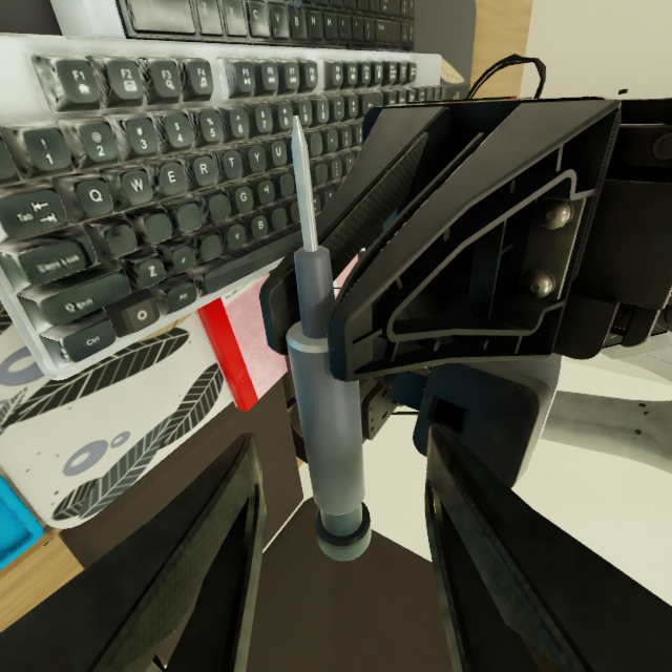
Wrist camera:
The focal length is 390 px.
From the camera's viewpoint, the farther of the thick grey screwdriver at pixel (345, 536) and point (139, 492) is point (139, 492).
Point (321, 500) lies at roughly 0.095m from the camera.
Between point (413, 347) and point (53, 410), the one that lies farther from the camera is point (53, 410).
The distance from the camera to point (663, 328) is 0.202m.
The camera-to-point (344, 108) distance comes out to 0.278m.
